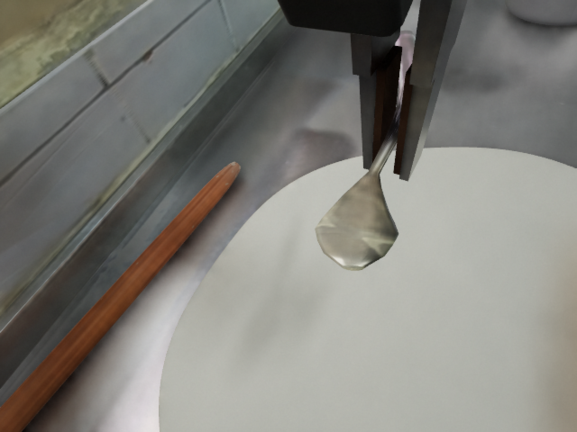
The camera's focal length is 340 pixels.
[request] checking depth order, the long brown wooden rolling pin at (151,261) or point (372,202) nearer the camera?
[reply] point (372,202)
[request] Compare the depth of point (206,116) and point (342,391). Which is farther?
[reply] point (206,116)
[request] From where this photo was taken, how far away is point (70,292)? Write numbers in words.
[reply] thirty-three centimetres
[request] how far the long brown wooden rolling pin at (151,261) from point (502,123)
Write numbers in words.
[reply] forty centimetres
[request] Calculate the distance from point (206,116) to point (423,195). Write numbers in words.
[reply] twenty-eight centimetres
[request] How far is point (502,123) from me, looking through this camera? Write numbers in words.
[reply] thirty-eight centimetres
